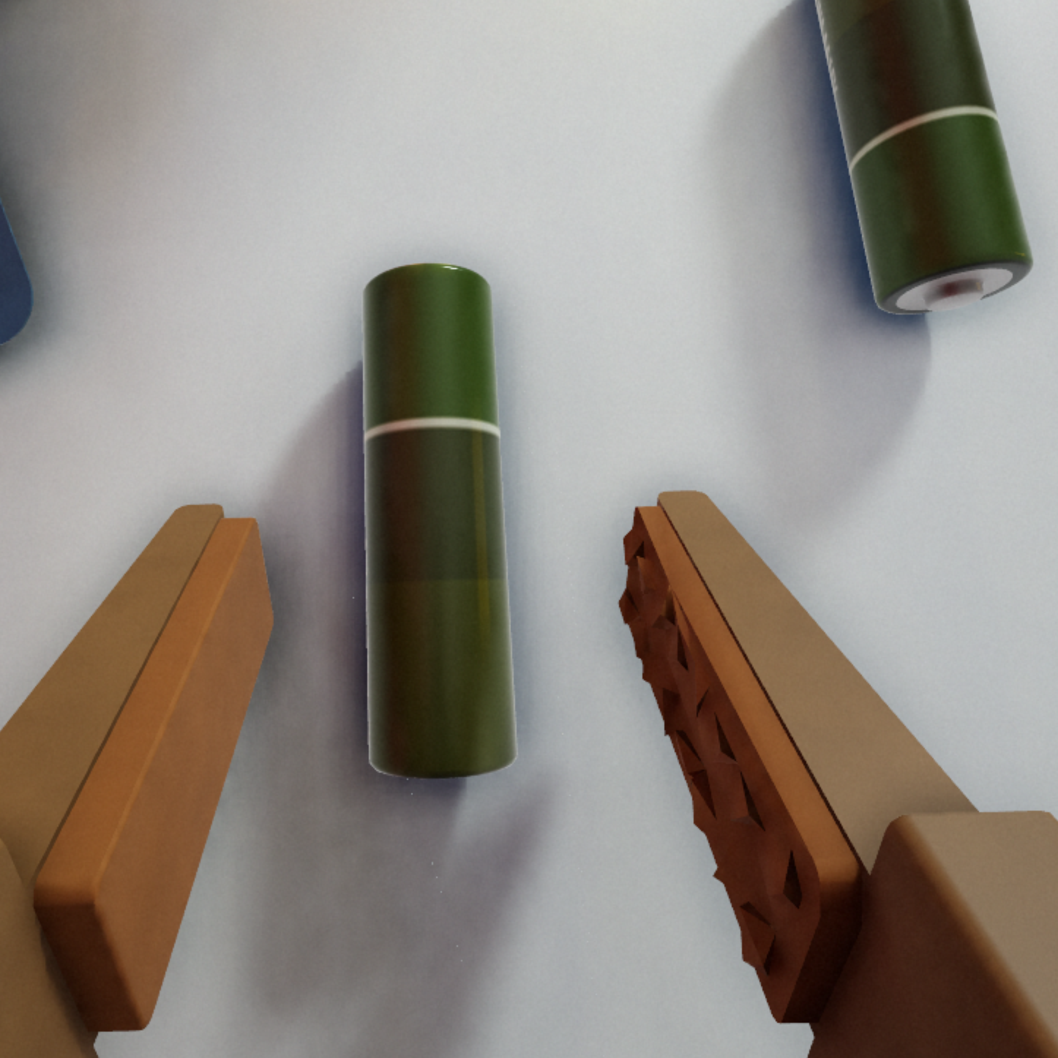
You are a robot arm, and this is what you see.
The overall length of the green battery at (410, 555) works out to 5 cm.
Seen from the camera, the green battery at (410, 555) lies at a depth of 7 cm.
